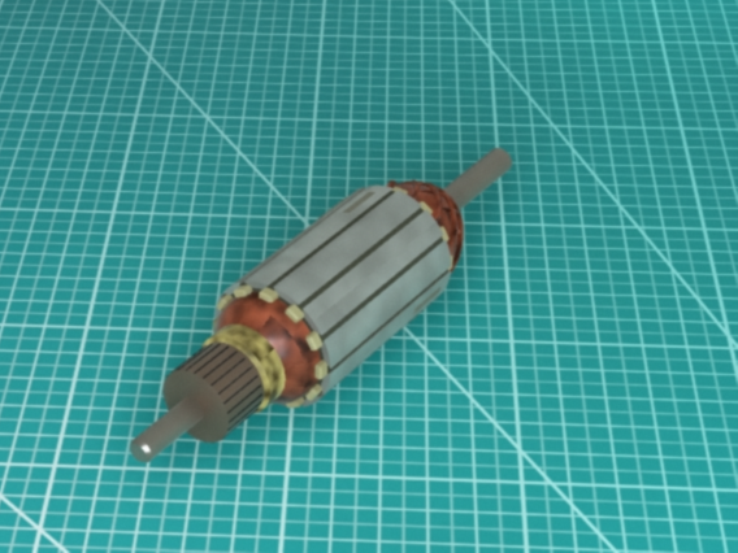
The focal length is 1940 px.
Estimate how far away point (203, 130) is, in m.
0.531
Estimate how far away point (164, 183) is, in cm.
50.8
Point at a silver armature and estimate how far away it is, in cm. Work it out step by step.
Position in the image: (318, 317)
Endpoints: (278, 249), (363, 360)
Size in pixels = √((363 - 278)² + (360 - 249)²) = 140 px
Real size ≈ 3.1 cm
Distance from the camera = focal length × real size / size in pixels = 1940 × 3.1 / 140 = 43.0 cm
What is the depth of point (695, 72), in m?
0.553
